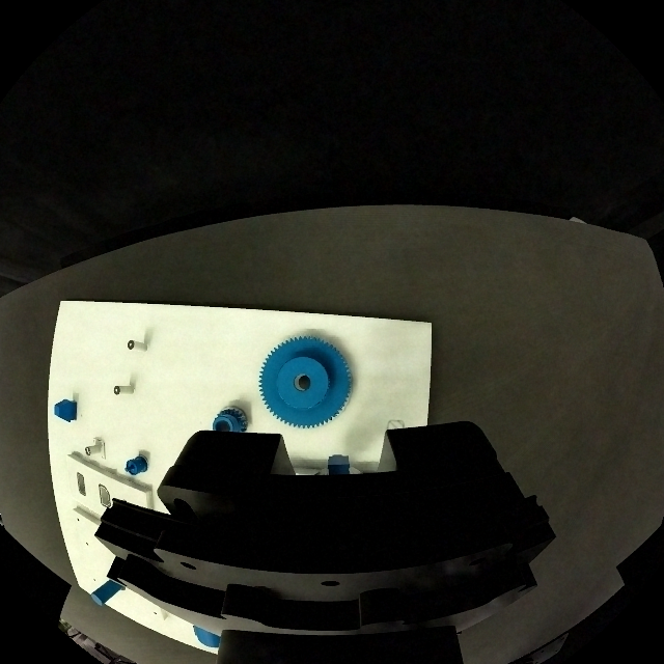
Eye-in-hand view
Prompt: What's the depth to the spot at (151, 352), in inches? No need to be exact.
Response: 8 in

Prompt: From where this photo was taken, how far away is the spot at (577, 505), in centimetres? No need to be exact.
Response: 17 cm

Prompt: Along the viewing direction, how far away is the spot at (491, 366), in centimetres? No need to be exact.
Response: 20 cm

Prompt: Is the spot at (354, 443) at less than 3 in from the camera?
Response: No

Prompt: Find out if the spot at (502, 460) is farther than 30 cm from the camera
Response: No

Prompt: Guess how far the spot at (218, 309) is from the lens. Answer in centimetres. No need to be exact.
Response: 20 cm

